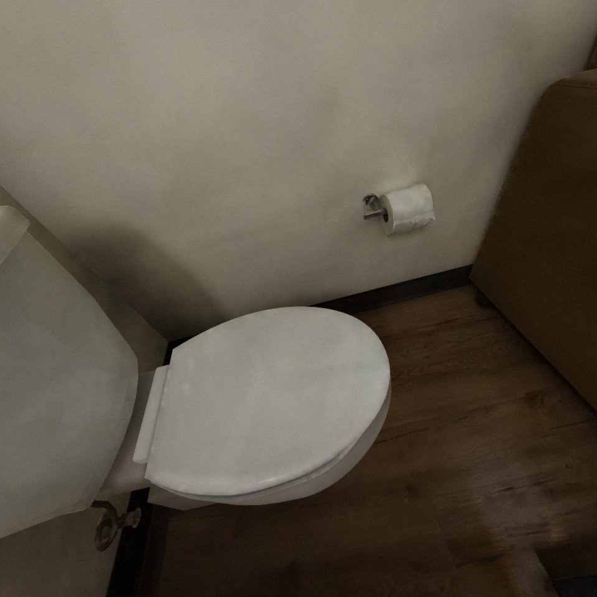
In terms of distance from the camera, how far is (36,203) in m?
0.621

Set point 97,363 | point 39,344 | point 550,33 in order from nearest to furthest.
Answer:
point 39,344 < point 97,363 < point 550,33

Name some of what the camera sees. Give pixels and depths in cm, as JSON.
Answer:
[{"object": "toilet paper roll", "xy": [417, 198], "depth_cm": 66.7}]

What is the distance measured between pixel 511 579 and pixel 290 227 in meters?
0.994

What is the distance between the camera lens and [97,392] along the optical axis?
1.451 ft

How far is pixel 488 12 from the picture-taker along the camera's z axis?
1.668ft

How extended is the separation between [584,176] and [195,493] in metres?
0.975

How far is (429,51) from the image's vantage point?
53.6 centimetres

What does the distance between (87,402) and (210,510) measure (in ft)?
1.876

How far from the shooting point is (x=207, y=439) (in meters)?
0.431

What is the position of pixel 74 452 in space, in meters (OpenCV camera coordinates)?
(-0.349, 0.239, 0.388)

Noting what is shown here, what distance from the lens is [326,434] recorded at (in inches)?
15.84

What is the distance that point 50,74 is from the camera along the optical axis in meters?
0.468

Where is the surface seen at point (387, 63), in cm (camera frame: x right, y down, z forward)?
(18.9, -50.4, 53.9)

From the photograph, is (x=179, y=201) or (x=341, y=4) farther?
(x=179, y=201)

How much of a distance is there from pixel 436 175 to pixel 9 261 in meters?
0.969

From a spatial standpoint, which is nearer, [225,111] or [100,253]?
[225,111]

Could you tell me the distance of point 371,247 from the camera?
887 mm
